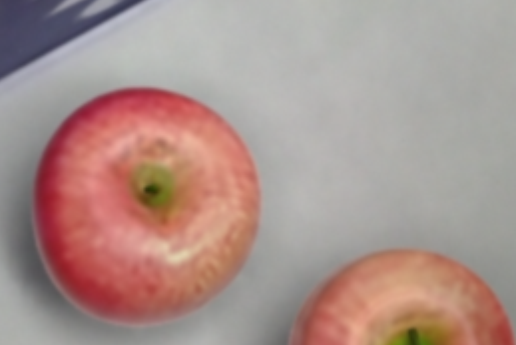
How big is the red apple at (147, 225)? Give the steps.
Physical size ≈ 8.0 cm
Edges: (147, 87), (147, 326)
Size in pixels = 326 − 87 = 239 px
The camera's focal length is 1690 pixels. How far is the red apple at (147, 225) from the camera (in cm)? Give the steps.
Distance from the camera = focal length × physical size / size in pixels = 1690 × 8.0 / 239 = 56.6 cm
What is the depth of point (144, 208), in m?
0.564
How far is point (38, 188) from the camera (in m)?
0.570
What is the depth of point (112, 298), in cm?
55.9
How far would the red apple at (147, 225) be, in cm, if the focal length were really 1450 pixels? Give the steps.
Distance from the camera = focal length × physical size / size in pixels = 1450 × 8.0 / 239 = 48.5 cm
